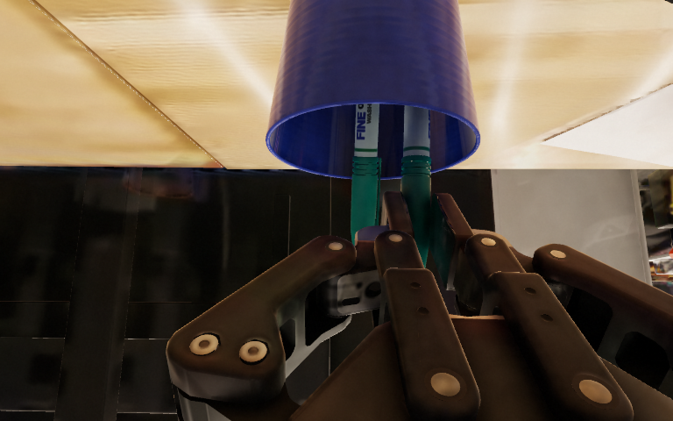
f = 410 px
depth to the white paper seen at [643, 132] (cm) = 36
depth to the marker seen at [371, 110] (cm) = 18
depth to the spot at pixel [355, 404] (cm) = 7
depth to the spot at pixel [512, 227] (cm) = 140
